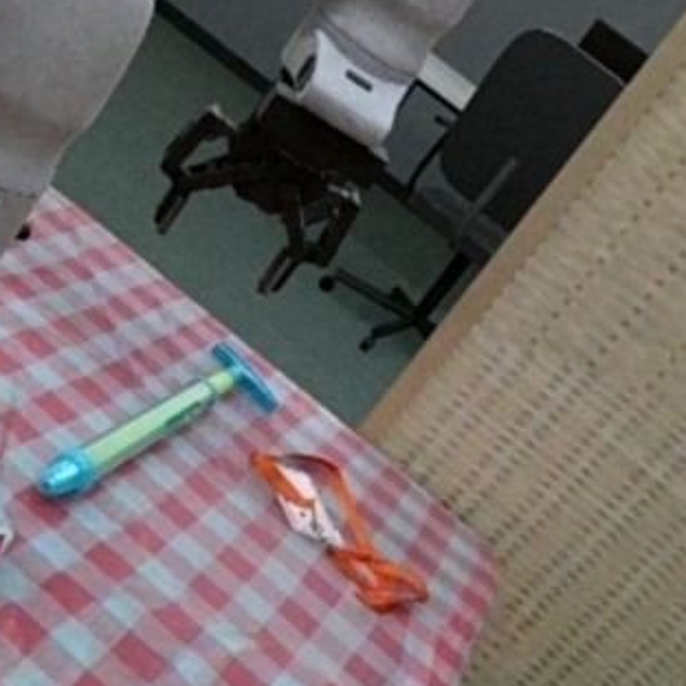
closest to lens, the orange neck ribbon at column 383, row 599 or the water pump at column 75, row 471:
The water pump.
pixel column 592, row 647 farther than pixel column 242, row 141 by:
0.4 meters.
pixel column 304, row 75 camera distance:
0.9 meters.
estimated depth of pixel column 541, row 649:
1.4 meters.
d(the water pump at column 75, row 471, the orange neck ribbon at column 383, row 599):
0.3 meters.
